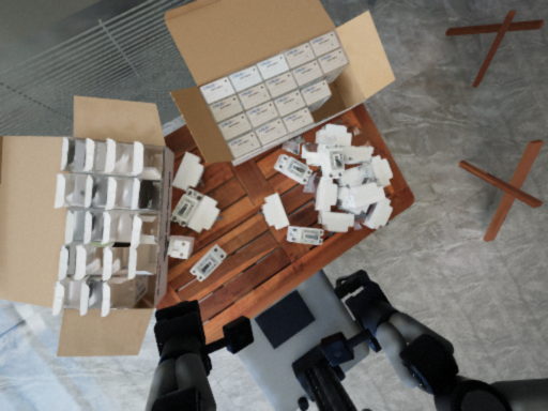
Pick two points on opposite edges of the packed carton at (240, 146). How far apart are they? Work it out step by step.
Real span: about 6.2 cm
Edge pixels: (230, 151), (257, 139)
Apparent span = sqrt((257 - 230)^2 + (151 - 139)^2) = 30 px
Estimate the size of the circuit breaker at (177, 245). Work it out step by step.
Real span: about 5.4 cm
Edge pixels: (166, 244), (192, 248)
Apparent span = sqrt((192 - 166)^2 + (248 - 244)^2) = 26 px
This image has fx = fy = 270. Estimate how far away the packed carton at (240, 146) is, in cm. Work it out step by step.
Depth = focal length * real span / apparent span = 270 * 6.2 / 30 = 55.8 cm
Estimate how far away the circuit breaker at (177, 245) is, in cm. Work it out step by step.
Depth = focal length * real span / apparent span = 270 * 5.4 / 26 = 56.1 cm
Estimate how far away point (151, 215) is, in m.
0.522
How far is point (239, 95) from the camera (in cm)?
54.8
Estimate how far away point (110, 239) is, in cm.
50.4
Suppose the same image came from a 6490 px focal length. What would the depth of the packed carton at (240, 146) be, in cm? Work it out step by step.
Depth = focal length * real span / apparent span = 6490 * 6.2 / 30 = 1341.3 cm
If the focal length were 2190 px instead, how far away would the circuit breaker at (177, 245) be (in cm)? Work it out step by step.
Depth = focal length * real span / apparent span = 2190 * 5.4 / 26 = 454.8 cm
